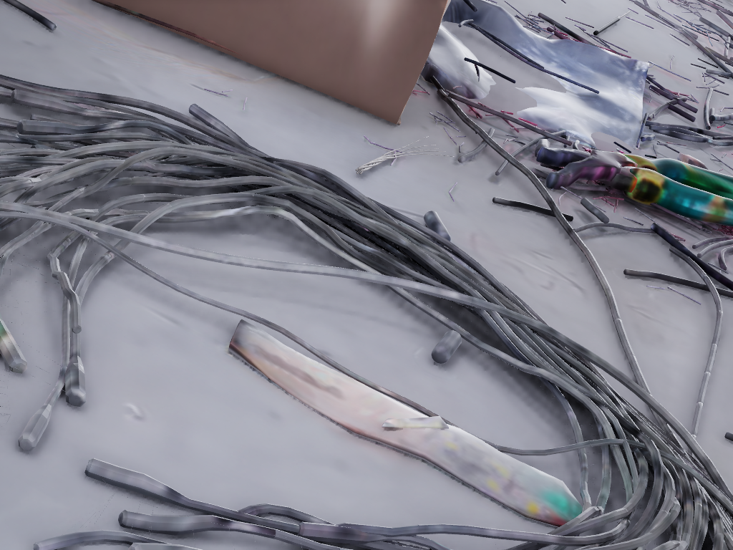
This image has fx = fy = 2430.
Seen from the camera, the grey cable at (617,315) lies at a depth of 129.7 centimetres.
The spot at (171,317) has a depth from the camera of 108.0 centimetres.
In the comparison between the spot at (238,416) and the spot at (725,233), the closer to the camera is the spot at (238,416).
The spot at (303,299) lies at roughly 115.9 centimetres from the camera.
